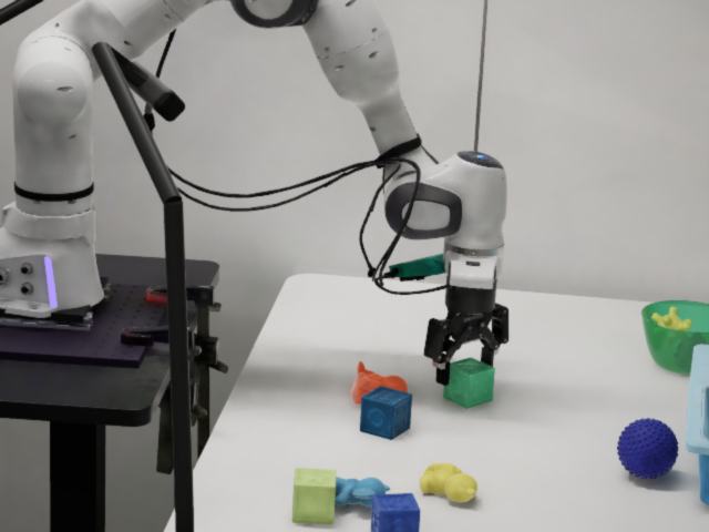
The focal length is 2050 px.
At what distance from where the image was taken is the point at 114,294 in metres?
3.093

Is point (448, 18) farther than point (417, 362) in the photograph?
Yes

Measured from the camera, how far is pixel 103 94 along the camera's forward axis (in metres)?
3.574

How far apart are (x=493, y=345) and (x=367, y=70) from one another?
0.483m

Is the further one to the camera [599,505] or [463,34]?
[463,34]

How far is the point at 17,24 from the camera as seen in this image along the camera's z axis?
355.4cm

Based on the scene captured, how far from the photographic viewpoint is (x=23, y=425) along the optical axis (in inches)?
149.47

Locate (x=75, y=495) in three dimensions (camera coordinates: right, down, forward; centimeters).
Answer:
(-41.6, 34.3, 306.4)

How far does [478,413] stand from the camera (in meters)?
3.051

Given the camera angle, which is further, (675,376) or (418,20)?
(418,20)

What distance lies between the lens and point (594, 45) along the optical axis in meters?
3.436

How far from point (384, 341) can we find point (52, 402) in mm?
744

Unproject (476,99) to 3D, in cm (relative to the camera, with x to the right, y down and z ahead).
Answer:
(20.8, -28.3, 349.1)

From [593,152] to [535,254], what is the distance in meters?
0.208

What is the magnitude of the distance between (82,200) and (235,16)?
68.0 centimetres

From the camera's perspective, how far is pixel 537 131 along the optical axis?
3495mm

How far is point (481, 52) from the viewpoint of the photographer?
346.5 cm
